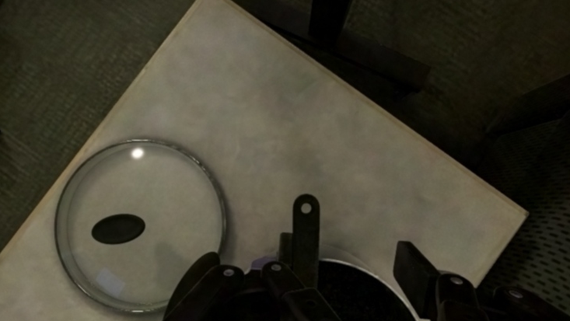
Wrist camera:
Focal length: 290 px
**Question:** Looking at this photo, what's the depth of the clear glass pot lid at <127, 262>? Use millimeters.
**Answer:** 354 mm

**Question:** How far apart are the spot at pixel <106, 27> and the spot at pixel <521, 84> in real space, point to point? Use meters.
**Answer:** 1.263 m

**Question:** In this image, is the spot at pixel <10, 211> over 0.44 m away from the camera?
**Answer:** Yes

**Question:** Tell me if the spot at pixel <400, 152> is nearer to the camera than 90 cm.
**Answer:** Yes

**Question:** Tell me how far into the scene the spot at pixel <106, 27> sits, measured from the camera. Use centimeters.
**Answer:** 90.8 cm

